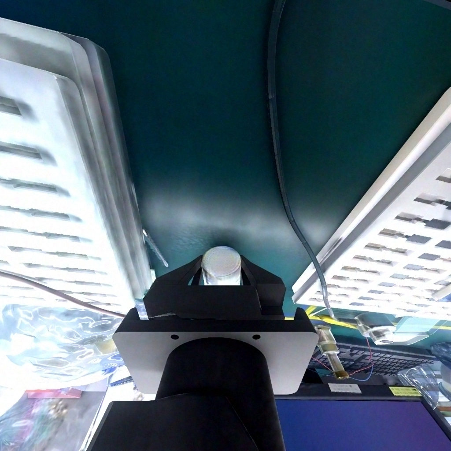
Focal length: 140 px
For a straight-on approach to the silver stepped cylinder at <377, 323>, shift the end effector 12 inches right and 7 inches down.
